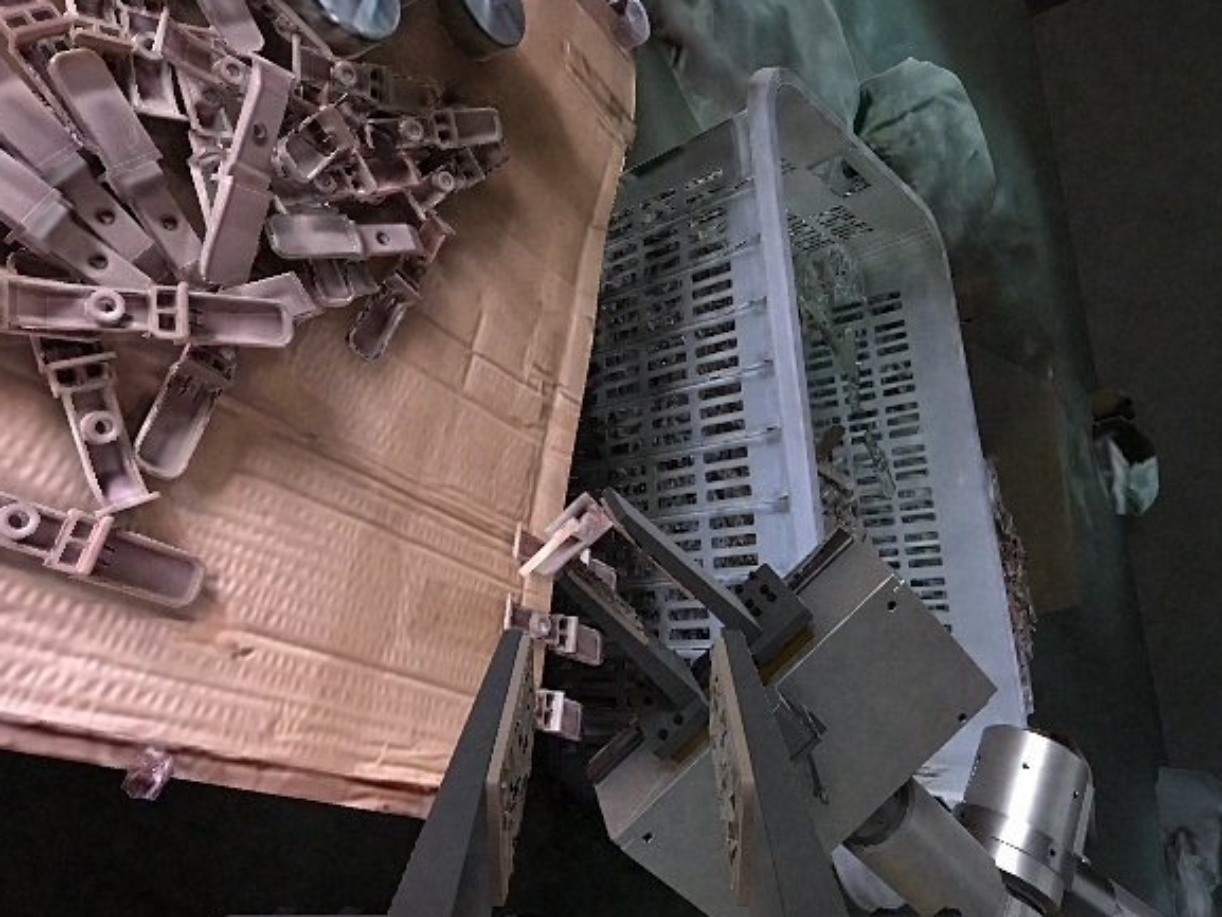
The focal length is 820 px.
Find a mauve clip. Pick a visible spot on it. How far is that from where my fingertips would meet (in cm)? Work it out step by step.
Where the fingertips would meet: pixel (622, 686), depth ≈ 17.8 cm
Mauve clip: pixel (267, 109), depth ≈ 35.3 cm
Forward = object depth − fingertip depth = 35.3 − 17.8 = 17.5 cm
Right of the fingertips ≈ -15.4 cm
Down from the fingertips ≈ -18.4 cm
Straight-line distance = √(forward² + right² + down²) = √(17.5² + (-15.4)² + (-18.4)²) = 29.7 cm
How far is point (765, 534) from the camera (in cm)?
76.3
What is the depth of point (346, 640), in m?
0.372
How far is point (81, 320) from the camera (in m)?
0.294
